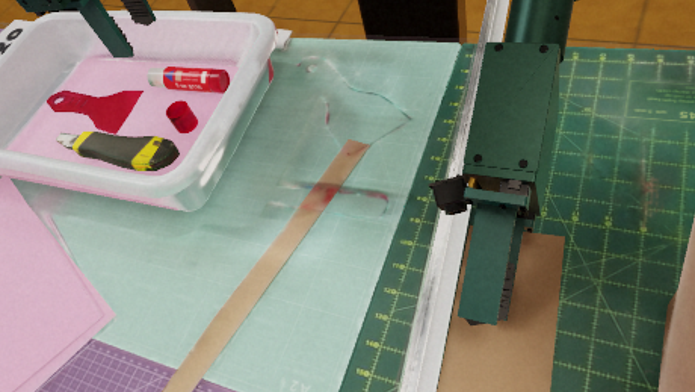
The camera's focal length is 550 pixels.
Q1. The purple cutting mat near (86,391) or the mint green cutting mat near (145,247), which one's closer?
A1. purple cutting mat

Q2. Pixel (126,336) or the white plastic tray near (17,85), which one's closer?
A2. pixel (126,336)

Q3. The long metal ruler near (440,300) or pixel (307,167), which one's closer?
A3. long metal ruler near (440,300)

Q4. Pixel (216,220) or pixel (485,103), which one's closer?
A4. pixel (485,103)

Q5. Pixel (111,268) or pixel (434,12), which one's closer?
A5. pixel (111,268)

